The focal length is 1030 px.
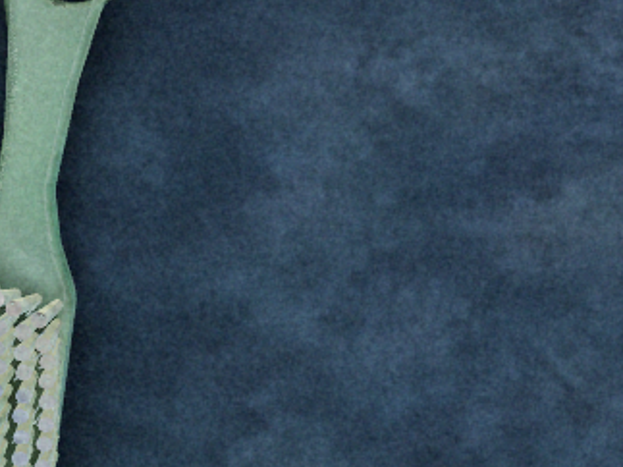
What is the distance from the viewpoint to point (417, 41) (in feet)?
0.818

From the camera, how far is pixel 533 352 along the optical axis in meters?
0.268

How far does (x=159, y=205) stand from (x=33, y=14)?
0.055 metres

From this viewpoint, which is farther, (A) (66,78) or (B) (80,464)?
(B) (80,464)

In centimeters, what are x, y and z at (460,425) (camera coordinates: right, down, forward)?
(3.9, 5.1, 27.3)

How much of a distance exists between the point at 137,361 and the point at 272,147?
0.220 ft

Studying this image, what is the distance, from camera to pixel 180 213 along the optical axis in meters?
0.260

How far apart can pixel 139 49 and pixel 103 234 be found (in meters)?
0.048

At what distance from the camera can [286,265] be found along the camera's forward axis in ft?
0.863

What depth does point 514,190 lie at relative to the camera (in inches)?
10.15

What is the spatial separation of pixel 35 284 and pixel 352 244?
3.15 inches

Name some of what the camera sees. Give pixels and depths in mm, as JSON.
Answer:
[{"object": "green brush", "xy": [24, 373], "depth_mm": 248}]

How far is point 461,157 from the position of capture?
0.256 m

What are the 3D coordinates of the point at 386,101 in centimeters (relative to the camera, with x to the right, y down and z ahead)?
(1.9, -3.3, 25.3)

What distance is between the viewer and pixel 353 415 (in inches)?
10.74

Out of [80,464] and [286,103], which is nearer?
[286,103]

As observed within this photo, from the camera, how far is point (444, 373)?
0.270m
